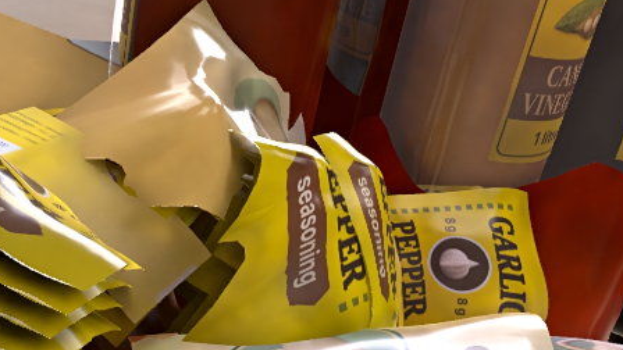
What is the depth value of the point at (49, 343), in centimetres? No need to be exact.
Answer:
14
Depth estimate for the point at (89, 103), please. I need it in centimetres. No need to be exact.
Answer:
24
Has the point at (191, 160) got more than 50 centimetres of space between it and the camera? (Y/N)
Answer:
N.
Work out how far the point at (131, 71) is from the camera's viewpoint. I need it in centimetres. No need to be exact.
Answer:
25
